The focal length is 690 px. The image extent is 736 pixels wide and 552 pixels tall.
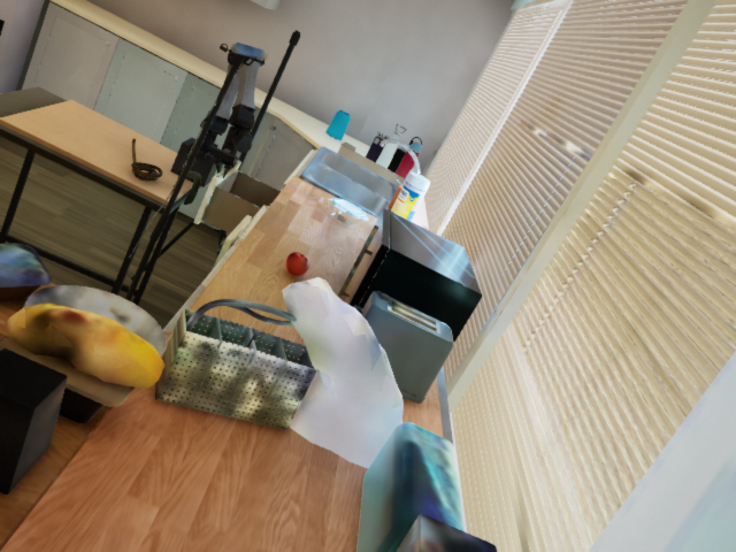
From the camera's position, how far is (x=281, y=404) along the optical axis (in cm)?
125.7

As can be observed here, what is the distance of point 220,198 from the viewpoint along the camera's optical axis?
2583mm

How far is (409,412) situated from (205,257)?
2806mm

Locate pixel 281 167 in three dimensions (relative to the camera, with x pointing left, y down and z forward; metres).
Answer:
(0.525, -0.657, 4.173)

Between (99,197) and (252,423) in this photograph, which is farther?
(99,197)

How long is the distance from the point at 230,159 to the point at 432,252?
93.2 centimetres

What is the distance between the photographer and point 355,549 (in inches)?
42.98

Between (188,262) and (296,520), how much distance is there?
3.051 metres

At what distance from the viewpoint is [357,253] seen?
2.454m

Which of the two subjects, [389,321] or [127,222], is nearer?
[389,321]

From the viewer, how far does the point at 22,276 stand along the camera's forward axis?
122.5cm

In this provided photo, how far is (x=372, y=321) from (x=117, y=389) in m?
0.654

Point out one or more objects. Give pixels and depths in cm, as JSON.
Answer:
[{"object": "white plastic bag", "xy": [339, 336], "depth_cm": 122.5}, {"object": "perforated basket", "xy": [262, 377], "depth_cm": 122.0}, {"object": "wipes canister", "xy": [419, 190], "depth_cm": 308.9}]

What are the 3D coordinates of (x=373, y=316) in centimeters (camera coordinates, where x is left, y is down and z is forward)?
(-1.2, 9.3, 156.4)

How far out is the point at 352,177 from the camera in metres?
3.800

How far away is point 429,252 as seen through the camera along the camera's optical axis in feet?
6.295

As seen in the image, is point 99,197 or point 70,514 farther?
point 99,197

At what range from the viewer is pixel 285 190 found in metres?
2.742
